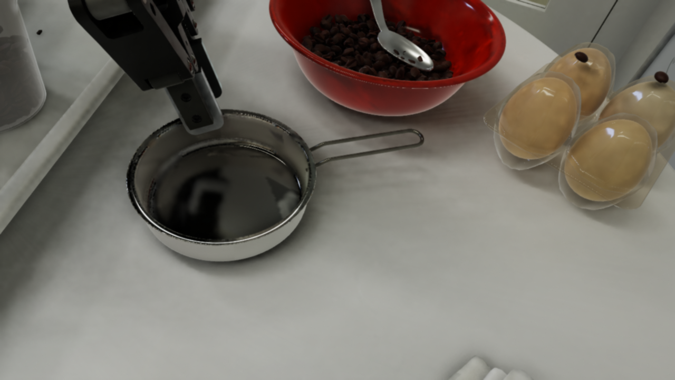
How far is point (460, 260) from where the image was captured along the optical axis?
25.1 centimetres

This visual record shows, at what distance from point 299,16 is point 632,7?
52.60 inches

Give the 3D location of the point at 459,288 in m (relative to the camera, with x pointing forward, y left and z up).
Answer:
(0.239, -0.065, -0.052)

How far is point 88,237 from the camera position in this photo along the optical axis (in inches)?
9.19

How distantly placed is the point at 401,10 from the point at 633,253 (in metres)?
0.248

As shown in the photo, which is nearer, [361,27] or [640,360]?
[640,360]

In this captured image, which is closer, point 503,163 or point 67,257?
point 67,257

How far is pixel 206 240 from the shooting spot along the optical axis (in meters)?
0.212

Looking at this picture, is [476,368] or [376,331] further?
[376,331]

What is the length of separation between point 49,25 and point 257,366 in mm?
304

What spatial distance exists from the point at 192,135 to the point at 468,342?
0.634 ft

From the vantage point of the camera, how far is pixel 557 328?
231 millimetres

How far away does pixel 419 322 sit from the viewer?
22.4 centimetres

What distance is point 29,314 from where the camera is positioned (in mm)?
204

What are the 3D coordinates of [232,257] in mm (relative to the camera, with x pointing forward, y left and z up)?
(226, 53, -34)

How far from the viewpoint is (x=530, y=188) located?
0.294 m

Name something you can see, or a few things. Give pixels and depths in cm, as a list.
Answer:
- small metal container [238,169]: 27.4 cm

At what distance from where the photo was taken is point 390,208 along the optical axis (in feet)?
0.885
